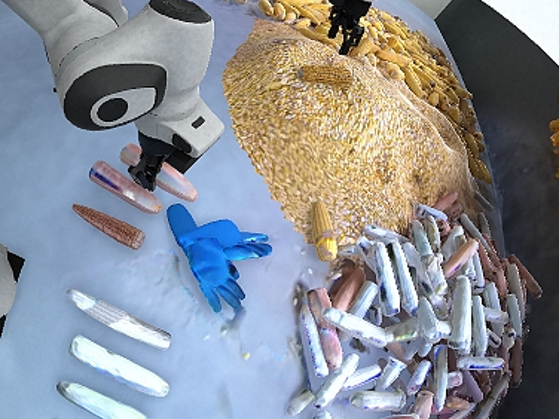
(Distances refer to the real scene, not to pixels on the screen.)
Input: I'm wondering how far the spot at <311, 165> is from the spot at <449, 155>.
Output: 62.5 cm
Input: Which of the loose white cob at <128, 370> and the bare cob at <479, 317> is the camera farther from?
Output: The bare cob
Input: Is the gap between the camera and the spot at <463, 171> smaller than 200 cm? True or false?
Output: True
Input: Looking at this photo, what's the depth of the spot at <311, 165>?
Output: 73.1 cm
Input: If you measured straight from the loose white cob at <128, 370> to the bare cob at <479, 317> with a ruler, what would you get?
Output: 79.7 cm
